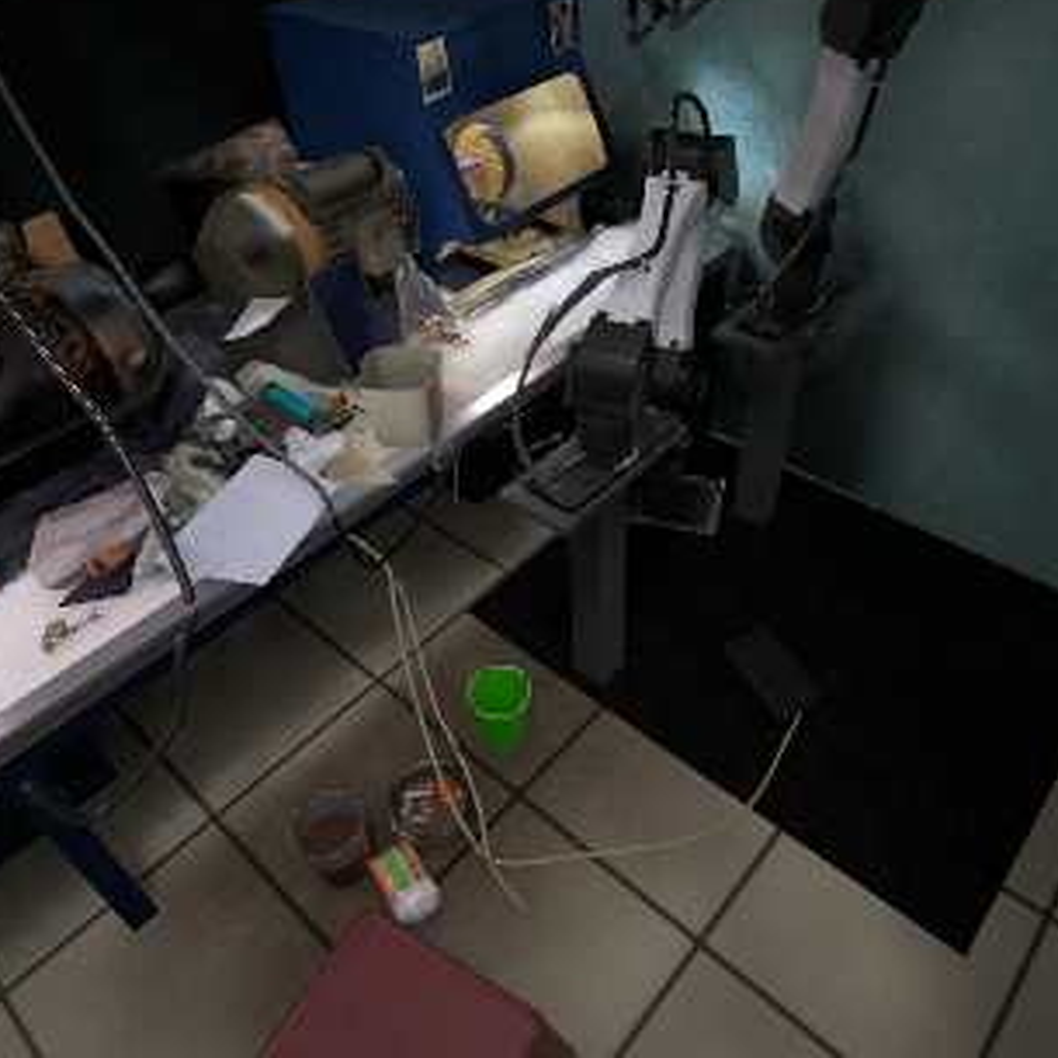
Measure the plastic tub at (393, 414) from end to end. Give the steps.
Real span ≈ 12.4 cm
Edge pixels: (398, 347), (398, 446)
Span in the image = 446 - 347 = 99 px
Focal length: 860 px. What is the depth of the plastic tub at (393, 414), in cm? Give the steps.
Distance = focal length · real span / span in the image = 860 · 12.4 / 99 = 107.7 cm
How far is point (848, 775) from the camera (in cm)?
111.8
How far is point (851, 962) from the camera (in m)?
0.956
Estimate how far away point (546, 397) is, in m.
1.189
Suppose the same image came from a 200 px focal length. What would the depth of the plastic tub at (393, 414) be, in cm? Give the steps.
Distance = focal length · real span / span in the image = 200 · 12.4 / 99 = 25.1 cm
